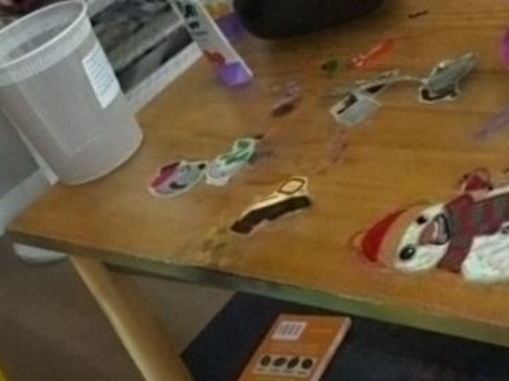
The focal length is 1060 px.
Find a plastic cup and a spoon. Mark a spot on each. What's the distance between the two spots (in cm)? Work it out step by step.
Plastic cup: at (32, 58), depth ≈ 89.2 cm
Spoon: at (454, 70), depth ≈ 86.2 cm
Gap in the image plane ≈ 35.6 cm
Depth gap = 89.2 − 86.2 = 3.0 cm
Straight-line distance = √(gap in the image plane² + depth gap²) = √(35.6² + 3.0²) = 35.7 cm
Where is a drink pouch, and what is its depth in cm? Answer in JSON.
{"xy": [222, 59], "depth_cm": 100.3}
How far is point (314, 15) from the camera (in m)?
1.023
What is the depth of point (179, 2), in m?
1.003
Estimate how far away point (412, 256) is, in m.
0.677
